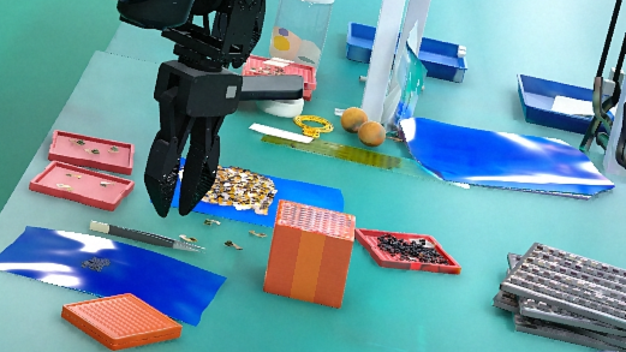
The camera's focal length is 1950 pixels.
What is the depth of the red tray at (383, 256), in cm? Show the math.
Actual size ≈ 10.4 cm
Edge pixels: (364, 247), (451, 256)
Size in the image = sqrt((451 - 364)^2 + (256 - 247)^2) = 87 px
Depth = focal length * actual size / size in the image = 1950 * 10.4 / 87 = 233.1 cm
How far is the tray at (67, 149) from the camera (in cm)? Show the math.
Actual size ≈ 10.2 cm
Edge pixels: (50, 144), (133, 160)
Size in the image = sqrt((133 - 50)^2 + (160 - 144)^2) = 85 px
Depth = focal length * actual size / size in the image = 1950 * 10.2 / 85 = 234.0 cm
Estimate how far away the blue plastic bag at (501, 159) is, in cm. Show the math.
Actual size ≈ 29.0 cm
Edge pixels: (405, 144), (605, 176)
Size in the image = sqrt((605 - 405)^2 + (176 - 144)^2) = 203 px
Depth = focal length * actual size / size in the image = 1950 * 29.0 / 203 = 278.6 cm
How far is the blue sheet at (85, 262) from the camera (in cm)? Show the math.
Actual size ≈ 22.1 cm
Edge pixels: (12, 242), (212, 299)
Size in the image = sqrt((212 - 12)^2 + (299 - 242)^2) = 208 px
Depth = focal length * actual size / size in the image = 1950 * 22.1 / 208 = 207.2 cm
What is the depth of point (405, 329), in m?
2.037
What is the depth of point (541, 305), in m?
2.104
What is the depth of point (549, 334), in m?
2.092
